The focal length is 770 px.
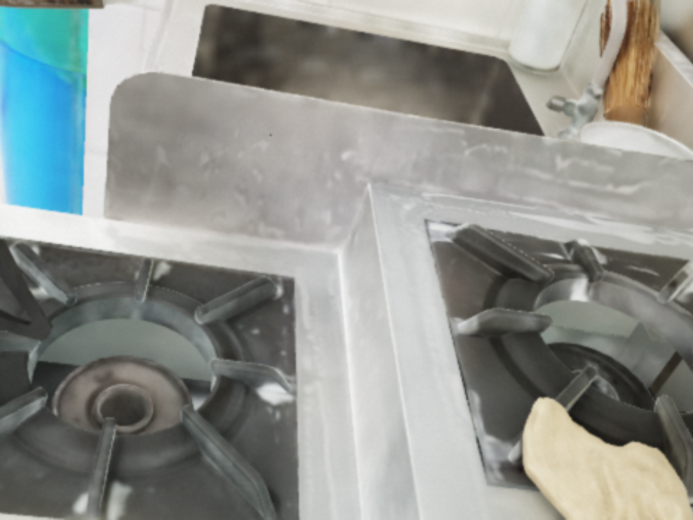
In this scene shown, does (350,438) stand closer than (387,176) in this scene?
Yes

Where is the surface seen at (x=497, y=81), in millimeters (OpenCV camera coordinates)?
(259, -307, 1340)

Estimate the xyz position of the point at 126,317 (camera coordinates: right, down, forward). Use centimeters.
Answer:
(-21.1, 5.5, 72.4)

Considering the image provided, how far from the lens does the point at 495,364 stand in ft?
2.04

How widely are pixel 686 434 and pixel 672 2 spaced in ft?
2.47

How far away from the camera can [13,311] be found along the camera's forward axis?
2.222 feet

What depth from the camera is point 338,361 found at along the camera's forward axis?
725mm

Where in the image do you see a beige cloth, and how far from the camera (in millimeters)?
(569, 477), 526 millimeters

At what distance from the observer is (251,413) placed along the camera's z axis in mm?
654

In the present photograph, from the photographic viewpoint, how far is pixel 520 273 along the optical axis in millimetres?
707

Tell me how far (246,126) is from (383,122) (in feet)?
0.43

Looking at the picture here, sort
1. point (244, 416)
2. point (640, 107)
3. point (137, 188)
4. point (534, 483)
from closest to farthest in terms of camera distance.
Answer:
1. point (534, 483)
2. point (244, 416)
3. point (137, 188)
4. point (640, 107)

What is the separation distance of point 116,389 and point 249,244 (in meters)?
0.21

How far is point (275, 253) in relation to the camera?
32.52 inches

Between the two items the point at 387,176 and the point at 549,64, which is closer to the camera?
the point at 387,176

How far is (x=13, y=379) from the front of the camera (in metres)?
0.61

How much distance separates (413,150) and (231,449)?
0.35 m

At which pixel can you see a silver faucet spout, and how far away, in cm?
(608,59), 105.6 cm

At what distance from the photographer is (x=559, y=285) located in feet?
2.37
